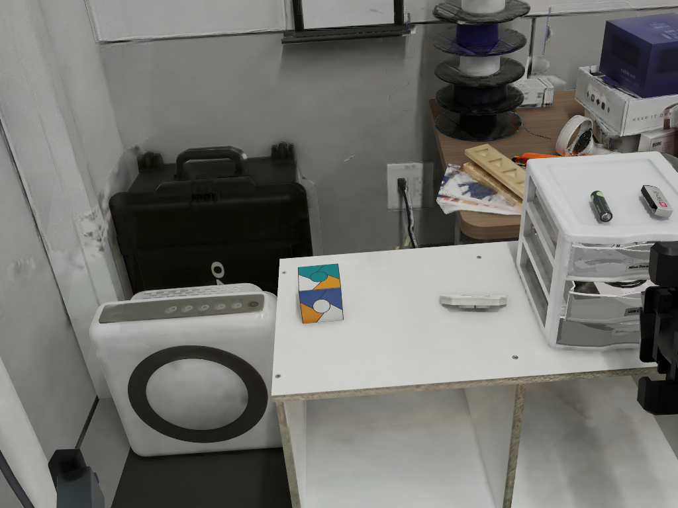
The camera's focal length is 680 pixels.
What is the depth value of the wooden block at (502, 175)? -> It's about 4.3 ft away.
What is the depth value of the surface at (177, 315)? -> It's about 4.9 ft away.
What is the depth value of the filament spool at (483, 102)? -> It's about 5.1 ft away.
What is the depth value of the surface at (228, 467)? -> It's about 5.7 ft away.
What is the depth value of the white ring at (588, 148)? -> It's about 4.6 ft away.
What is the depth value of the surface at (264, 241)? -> It's about 5.8 ft away.
